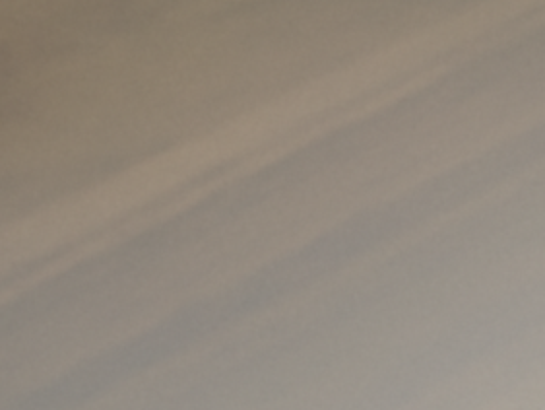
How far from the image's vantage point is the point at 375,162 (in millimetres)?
576

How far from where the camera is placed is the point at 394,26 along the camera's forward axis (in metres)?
0.587

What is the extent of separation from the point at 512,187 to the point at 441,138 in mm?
11

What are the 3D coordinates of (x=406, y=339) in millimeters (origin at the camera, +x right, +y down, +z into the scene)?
(16, 16, 563)

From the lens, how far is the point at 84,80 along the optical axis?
0.583 meters

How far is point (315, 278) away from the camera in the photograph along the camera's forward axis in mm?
568

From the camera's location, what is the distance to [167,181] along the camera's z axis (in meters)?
0.575

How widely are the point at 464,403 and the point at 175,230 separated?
4.3cm

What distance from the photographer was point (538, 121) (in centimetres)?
57.9

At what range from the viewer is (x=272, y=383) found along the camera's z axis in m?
0.560

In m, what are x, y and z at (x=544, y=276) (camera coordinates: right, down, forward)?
(0.034, 0.009, 0.568)

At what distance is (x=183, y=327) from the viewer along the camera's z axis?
1.851 ft

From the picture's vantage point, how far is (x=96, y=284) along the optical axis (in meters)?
0.567

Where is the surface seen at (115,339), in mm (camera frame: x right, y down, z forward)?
(-19, 16, 563)
